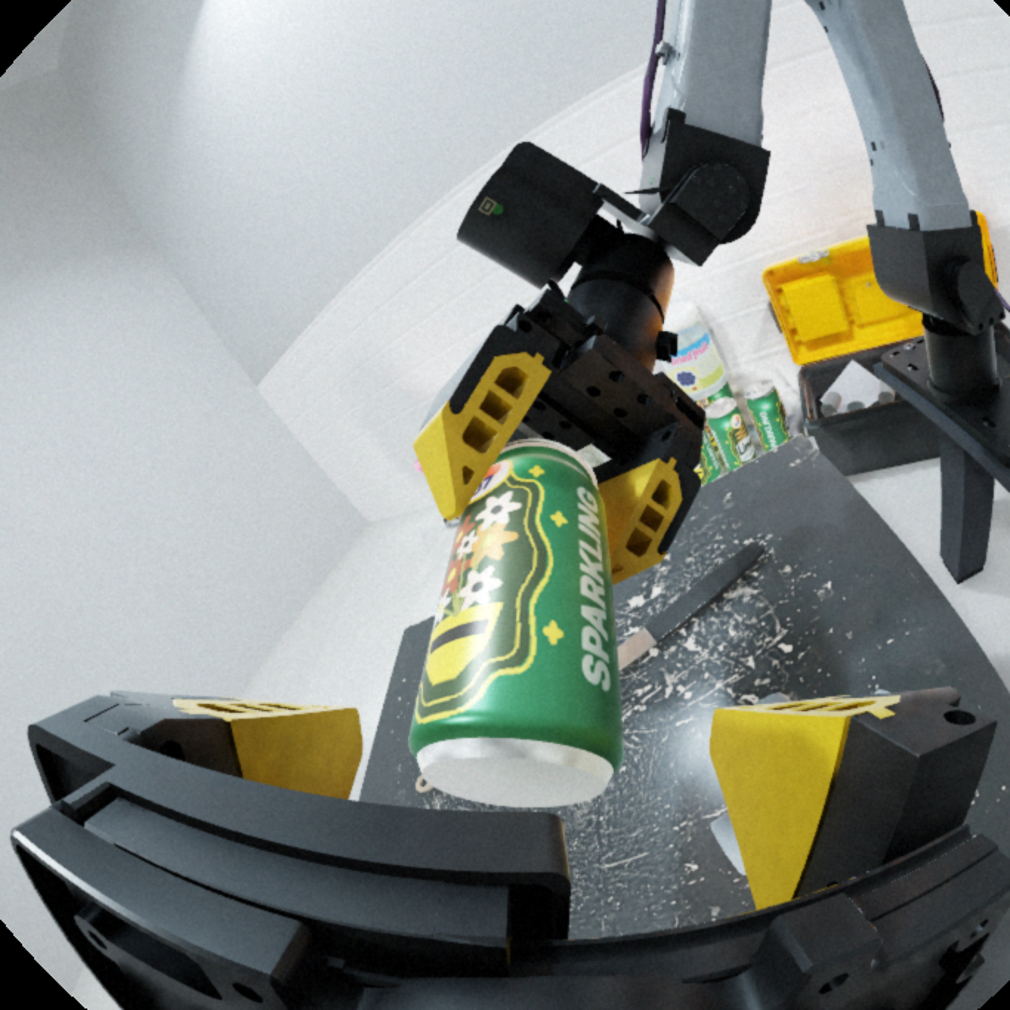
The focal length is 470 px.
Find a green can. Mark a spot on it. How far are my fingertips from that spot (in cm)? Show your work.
Where the fingertips would meet: pixel (536, 745), depth ≈ 11.2 cm
Green can: pixel (485, 695), depth ≈ 9.6 cm
Forward = object depth - fingertip depth = 9.6 - 11.2 = -1.6 cm
Right of the fingertips ≈ -1.1 cm
Down from the fingertips ≈ -2.2 cm
Straight-line distance = √(forward² + right² + down²) = √((-1.6)² + (-1.1)² + (-2.2)²) = 2.9 cm
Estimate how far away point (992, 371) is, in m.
0.221
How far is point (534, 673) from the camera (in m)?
0.100
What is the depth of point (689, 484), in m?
0.194
